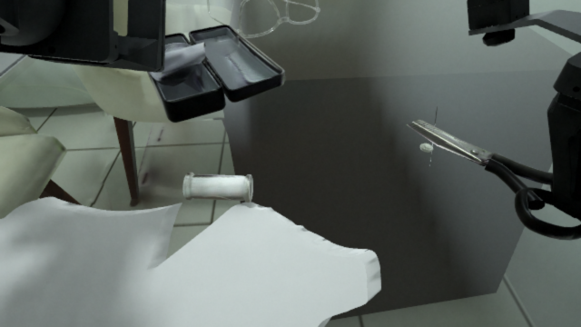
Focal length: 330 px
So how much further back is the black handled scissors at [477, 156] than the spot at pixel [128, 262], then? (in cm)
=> 4.2 centimetres
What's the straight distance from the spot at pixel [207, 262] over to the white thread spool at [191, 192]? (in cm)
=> 6.0 centimetres
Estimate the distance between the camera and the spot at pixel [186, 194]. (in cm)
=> 24.8 centimetres
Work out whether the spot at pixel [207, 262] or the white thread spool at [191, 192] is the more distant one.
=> the white thread spool at [191, 192]
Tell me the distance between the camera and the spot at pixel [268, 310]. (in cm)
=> 18.5 centimetres
